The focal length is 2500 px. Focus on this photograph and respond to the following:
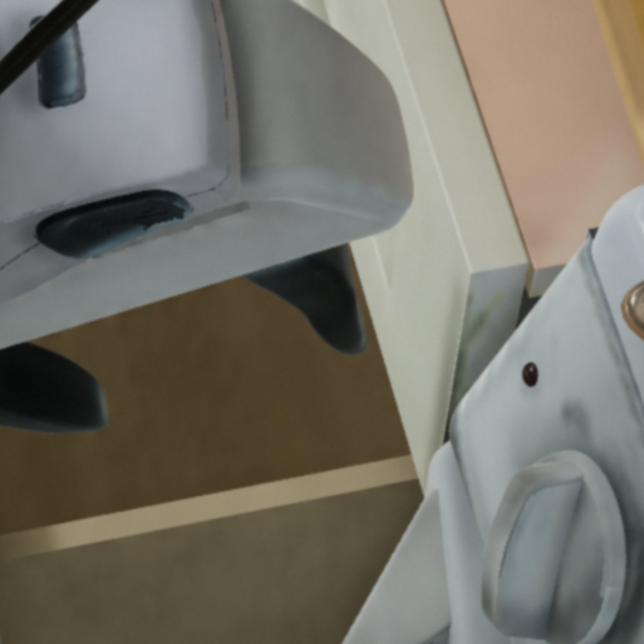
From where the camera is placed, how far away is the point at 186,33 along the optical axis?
20.65 inches

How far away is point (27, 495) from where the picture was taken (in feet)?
3.87

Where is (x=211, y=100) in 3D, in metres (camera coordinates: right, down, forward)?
(-0.023, -0.046, 0.521)

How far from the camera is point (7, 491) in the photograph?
3.876 feet

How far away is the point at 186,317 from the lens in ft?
4.05

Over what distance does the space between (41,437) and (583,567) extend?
55.4cm

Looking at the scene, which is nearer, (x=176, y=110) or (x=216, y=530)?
(x=176, y=110)

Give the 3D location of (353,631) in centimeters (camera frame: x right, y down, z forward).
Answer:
(1.0, 9.5, 76.6)

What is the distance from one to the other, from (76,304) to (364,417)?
1.994ft

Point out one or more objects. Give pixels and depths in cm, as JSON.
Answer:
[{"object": "stove knob", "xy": [548, 583], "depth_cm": 69.4}]

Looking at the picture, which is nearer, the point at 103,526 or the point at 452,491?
the point at 452,491

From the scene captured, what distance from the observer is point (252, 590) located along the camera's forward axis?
957 millimetres

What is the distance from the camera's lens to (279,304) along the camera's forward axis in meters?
1.24

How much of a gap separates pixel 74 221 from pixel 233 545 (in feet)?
1.34

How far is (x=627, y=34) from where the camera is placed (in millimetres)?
749

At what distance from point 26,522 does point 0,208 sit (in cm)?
67.1

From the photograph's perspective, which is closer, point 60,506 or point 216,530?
point 216,530

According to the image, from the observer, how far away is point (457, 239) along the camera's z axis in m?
0.74
